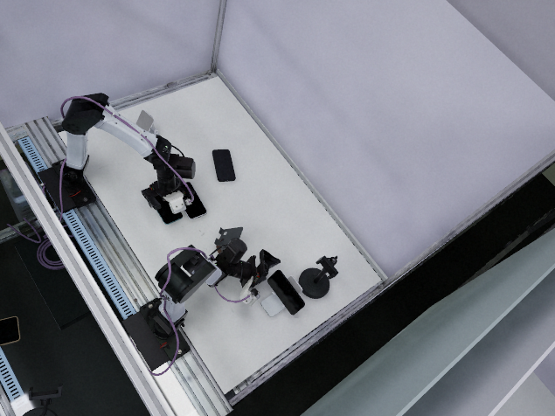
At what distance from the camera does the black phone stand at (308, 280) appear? ~1.68 m
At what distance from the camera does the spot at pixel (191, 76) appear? ~2.07 m
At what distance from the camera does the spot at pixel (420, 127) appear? ~1.35 m
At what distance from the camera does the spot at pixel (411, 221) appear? ~1.55 m
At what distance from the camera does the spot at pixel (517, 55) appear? ~1.47 m
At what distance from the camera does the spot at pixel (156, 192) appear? ~1.59 m
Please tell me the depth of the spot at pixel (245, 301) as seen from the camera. ~1.46 m
